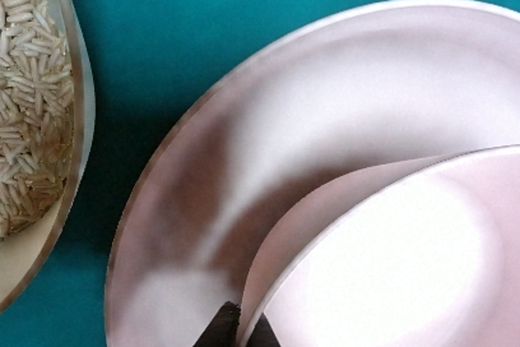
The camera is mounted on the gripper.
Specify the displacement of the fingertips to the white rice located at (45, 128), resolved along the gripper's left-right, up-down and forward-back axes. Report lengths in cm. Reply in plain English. Move the gripper 5.6 cm to the left, 5.7 cm up and 0.9 cm forward.
